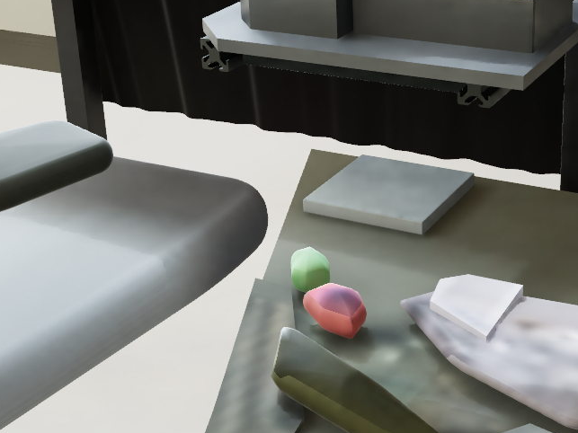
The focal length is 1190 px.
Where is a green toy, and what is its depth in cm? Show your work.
Location: (308, 265)
Opposite edges: (291, 269), (329, 269)
Apparent size = 329 − 291 = 38 px
Physical size ≈ 2.8 cm
Depth = focal length × physical size ÷ apparent size = 1190 × 2.8 ÷ 38 = 87.7 cm
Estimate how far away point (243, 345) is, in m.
0.801
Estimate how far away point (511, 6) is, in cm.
66.1
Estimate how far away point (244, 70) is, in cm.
204.7
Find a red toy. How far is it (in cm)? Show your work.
Location: (324, 305)
Opposite edges: (321, 326), (349, 288)
Apparent size = √((349 − 321)² + (326 − 288)²) = 47 px
Physical size ≈ 3.3 cm
Depth = focal length × physical size ÷ apparent size = 1190 × 3.3 ÷ 47 = 83.6 cm
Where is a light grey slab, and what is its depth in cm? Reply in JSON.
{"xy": [394, 181], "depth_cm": 102.9}
